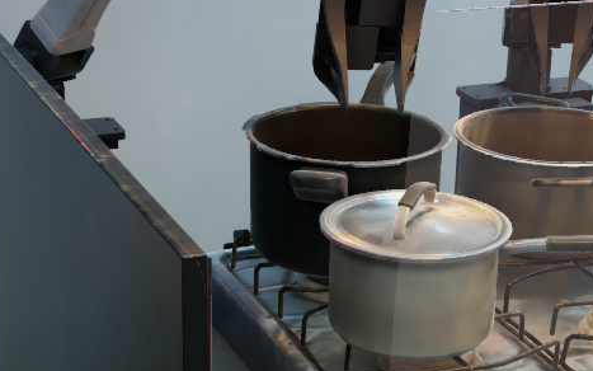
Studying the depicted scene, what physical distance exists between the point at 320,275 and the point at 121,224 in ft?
1.217

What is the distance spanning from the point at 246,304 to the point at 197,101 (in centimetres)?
123.4

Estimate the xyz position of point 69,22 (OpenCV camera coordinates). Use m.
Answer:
(-0.269, -0.193, 1.888)

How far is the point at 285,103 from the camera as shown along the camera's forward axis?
9.552ft

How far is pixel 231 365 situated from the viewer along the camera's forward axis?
1.708 meters

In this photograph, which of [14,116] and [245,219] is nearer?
[14,116]

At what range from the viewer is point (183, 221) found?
291.2 centimetres

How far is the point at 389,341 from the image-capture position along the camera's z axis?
57.15 inches

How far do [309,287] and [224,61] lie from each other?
127.2 cm

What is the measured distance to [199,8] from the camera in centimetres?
279.1

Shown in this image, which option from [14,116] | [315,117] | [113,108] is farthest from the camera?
[113,108]

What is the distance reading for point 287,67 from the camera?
113.80 inches

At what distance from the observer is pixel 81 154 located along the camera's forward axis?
4.625 feet

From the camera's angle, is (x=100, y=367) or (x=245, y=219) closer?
(x=100, y=367)

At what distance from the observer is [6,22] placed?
2.674 metres

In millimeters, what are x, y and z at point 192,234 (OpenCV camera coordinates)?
(-193, 91, 2927)

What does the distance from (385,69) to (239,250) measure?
280 mm
